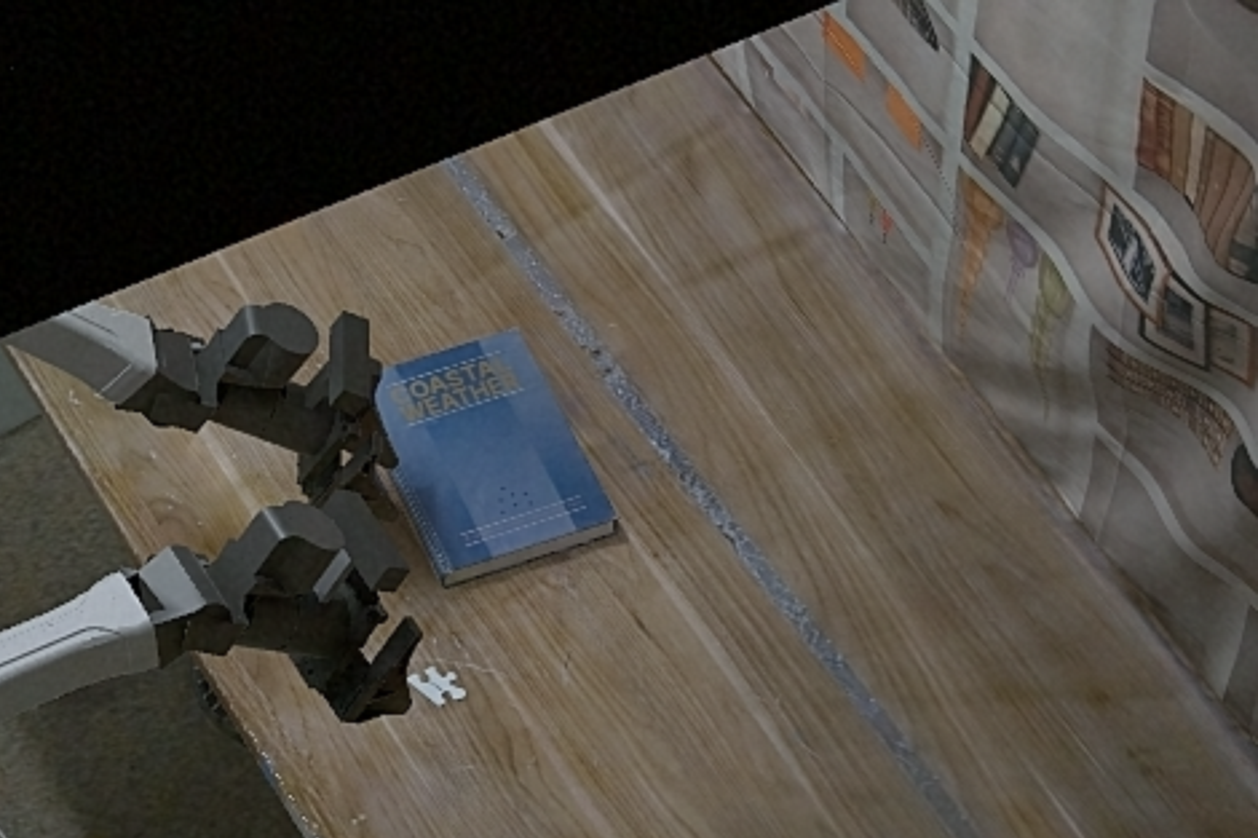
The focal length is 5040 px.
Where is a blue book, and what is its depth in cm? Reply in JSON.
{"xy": [485, 427], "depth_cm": 451.0}
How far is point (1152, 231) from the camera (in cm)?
406.8
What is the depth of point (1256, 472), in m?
4.075
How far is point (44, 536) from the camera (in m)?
5.626
